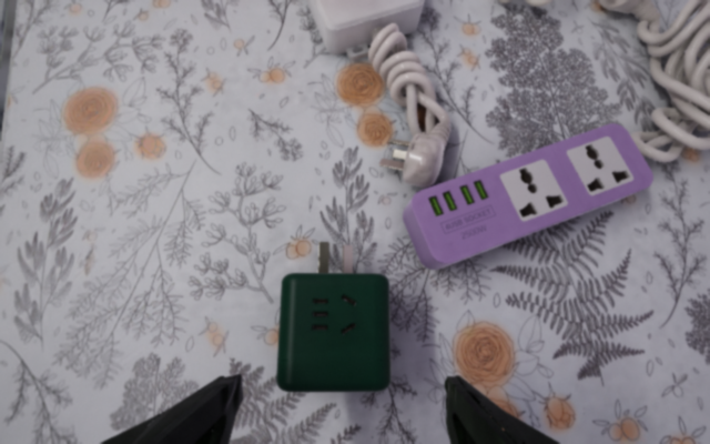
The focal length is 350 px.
How much farther away does the purple power strip @ 602,173 sit than the dark green plug adapter @ 351,330? Approx. 54 millimeters.
How much farther away does the spot at 569,32 sit than the spot at 691,351? Approx. 58 millimeters.
How much farther away does the spot at 703,172 sit than the spot at 697,427? Approx. 43 millimeters.
How much farther away does the spot at 188,57 sit than the spot at 231,300? Approx. 43 millimeters.
Determine the distance from the spot at 569,32 to the purple power strip @ 602,173. Approx. 143 millimeters.
Tell me the distance from the viewpoint to the spot at 72,109. Approx. 258 millimeters.
Distance between the dark green plug adapter @ 351,330 and the spot at 691,351 please Approx. 236 millimeters.
